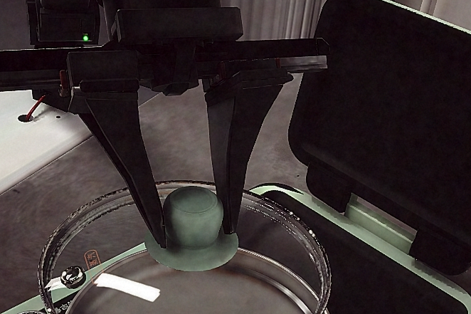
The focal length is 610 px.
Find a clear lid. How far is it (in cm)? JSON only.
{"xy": [176, 295], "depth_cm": 29.6}
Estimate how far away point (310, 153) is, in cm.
60.7
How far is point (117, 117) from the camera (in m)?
0.276
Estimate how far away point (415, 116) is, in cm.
53.2
